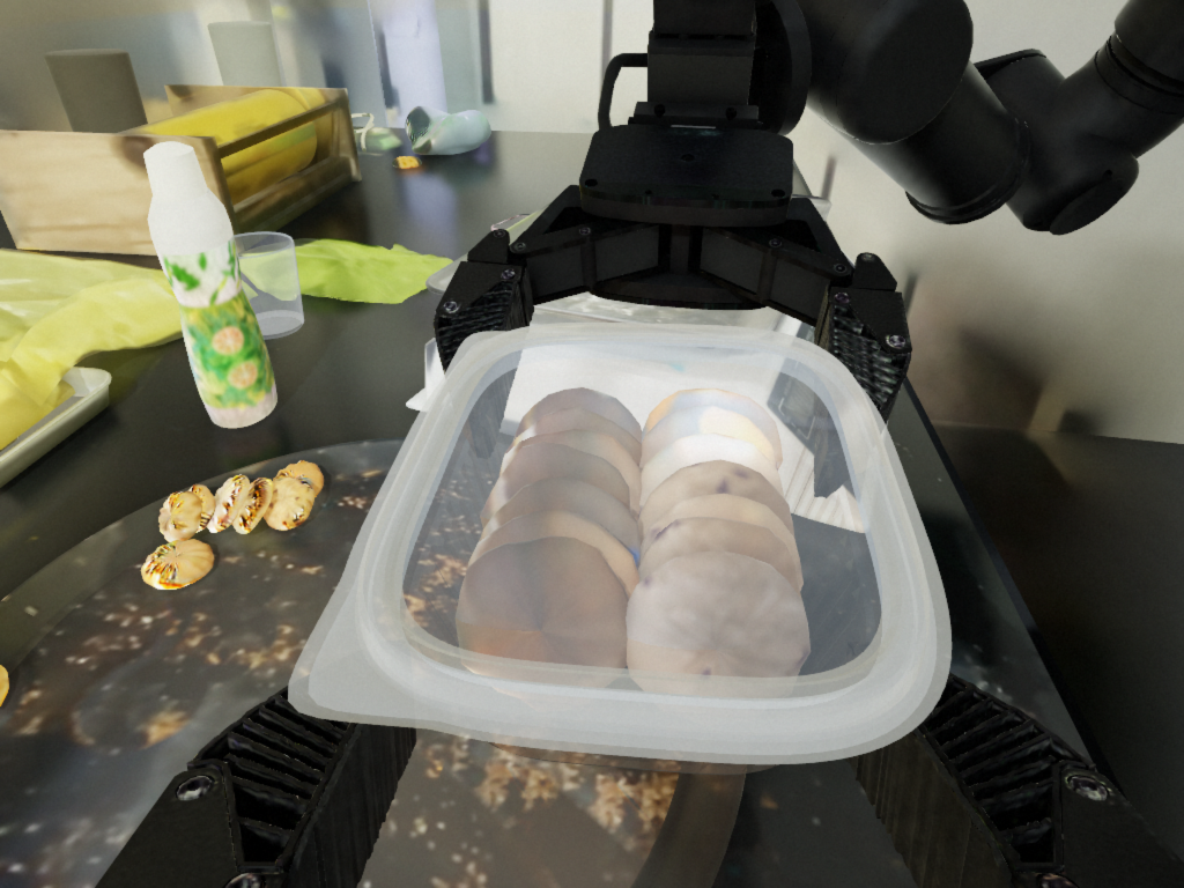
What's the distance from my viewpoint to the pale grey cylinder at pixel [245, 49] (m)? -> 1.350 m
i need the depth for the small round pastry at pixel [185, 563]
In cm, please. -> 43.1 cm
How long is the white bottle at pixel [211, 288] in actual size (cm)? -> 16.9 cm
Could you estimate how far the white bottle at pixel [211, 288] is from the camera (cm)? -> 51.7 cm
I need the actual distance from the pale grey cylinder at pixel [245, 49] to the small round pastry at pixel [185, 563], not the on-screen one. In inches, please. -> 50.5 in
